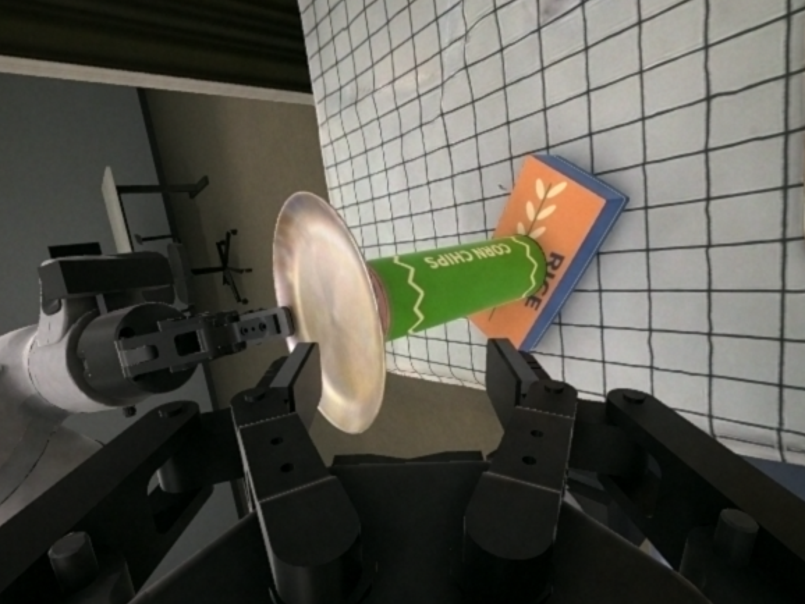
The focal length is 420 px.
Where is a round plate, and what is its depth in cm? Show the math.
Location: (343, 308)
Endpoints: (301, 190), (359, 432)
Size in the image = √((359 − 301)² + (432 − 190)²) = 249 px
True size ≈ 13.7 cm
Depth = focal length × true size / size in the image = 420 × 13.7 / 249 = 23.1 cm
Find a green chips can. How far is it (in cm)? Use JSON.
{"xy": [424, 302], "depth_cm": 31.5}
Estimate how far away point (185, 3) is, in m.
0.815
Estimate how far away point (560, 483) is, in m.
0.068
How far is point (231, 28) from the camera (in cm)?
88.6
